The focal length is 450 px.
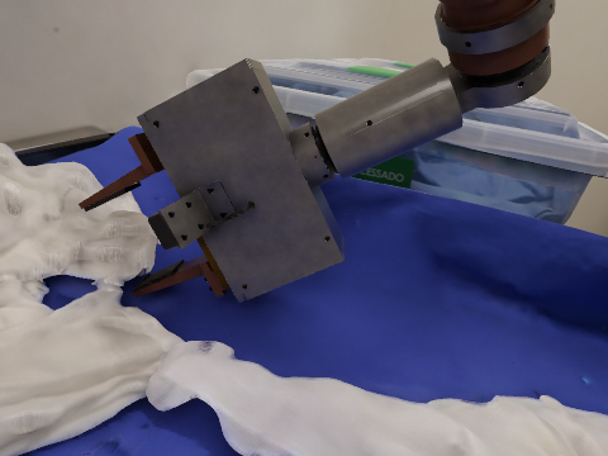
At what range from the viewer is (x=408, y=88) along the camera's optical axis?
10.62 inches

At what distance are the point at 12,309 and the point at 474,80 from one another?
1.021 feet

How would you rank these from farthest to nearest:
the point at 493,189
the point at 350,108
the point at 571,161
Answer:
the point at 493,189
the point at 571,161
the point at 350,108

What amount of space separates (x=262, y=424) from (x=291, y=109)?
394 millimetres

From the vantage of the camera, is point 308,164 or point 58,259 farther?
point 58,259

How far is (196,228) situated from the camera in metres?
0.29

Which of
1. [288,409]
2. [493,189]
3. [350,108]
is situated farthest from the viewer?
[493,189]

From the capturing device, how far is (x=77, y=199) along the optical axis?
0.34 meters

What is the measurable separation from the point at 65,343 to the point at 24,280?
6.1 cm

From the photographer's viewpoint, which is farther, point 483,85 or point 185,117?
point 185,117

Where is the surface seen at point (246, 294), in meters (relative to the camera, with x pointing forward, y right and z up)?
(0.319, -0.041, -0.047)

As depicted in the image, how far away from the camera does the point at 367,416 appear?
0.24 metres

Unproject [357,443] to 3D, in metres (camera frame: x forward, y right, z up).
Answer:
(0.226, 0.027, -0.109)

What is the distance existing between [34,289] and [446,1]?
0.31 m

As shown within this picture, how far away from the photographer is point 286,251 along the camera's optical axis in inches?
12.05

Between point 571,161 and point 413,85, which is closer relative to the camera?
point 413,85

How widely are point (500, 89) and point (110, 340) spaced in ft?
0.91

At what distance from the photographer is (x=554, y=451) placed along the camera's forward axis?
0.710 ft

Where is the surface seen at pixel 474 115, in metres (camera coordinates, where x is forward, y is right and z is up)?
(0.521, 0.200, 0.131)

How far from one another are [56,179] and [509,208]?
18.40 inches

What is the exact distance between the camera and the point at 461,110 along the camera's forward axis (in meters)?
0.28

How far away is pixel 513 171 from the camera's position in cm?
50.6

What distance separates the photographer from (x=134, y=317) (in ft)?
0.96
